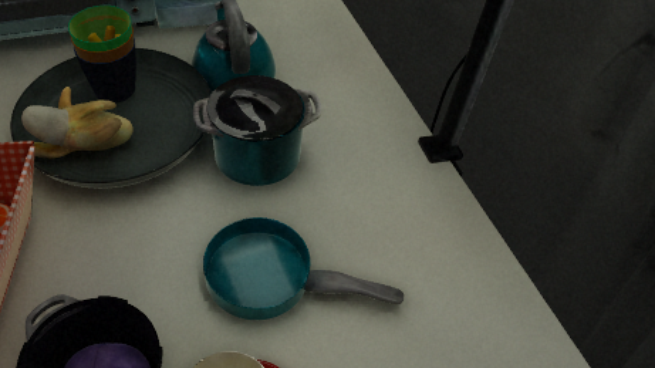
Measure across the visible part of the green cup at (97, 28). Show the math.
Actual size: about 8.3 cm
Opposite edges: (68, 28), (132, 28)
Size in pixels = 132 - 68 = 64 px
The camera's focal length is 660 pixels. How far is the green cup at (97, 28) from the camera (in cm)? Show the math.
Distance = focal length * actual size / size in pixels = 660 * 8.3 / 64 = 85.6 cm
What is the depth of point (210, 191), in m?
0.795
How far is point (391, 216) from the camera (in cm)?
77.7
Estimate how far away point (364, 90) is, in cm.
93.7
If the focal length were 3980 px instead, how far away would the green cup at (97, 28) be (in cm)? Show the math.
Distance = focal length * actual size / size in pixels = 3980 * 8.3 / 64 = 516.2 cm
